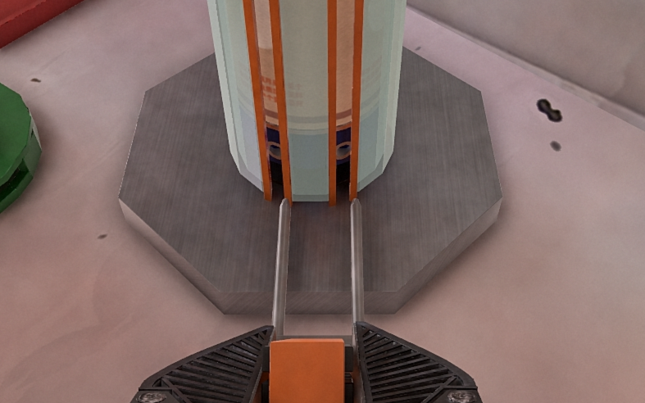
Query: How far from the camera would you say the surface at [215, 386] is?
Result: Roughly 15.5 centimeters.
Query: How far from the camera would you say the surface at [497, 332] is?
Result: Roughly 27.0 centimeters.
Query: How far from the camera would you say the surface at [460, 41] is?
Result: Roughly 38.5 centimeters.
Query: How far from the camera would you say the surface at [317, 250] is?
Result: Roughly 27.5 centimeters.
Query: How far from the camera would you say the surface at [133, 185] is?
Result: Roughly 29.8 centimeters.
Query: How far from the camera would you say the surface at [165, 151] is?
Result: Roughly 31.0 centimeters.
